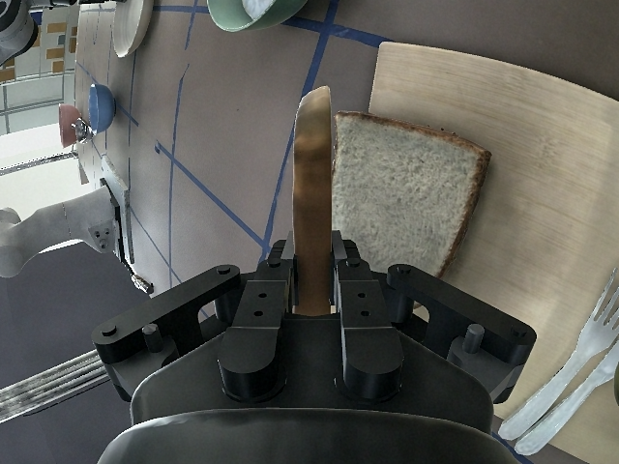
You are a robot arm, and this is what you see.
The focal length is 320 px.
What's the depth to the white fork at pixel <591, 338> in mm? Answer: Approximately 135 millimetres.
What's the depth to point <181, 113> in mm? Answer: Approximately 418 millimetres.
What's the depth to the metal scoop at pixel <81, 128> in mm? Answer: Approximately 942 millimetres.
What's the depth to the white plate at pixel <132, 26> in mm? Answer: Approximately 475 millimetres.
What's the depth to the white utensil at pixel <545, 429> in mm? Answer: Approximately 160 millimetres.
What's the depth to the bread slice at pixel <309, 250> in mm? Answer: Approximately 127 millimetres.
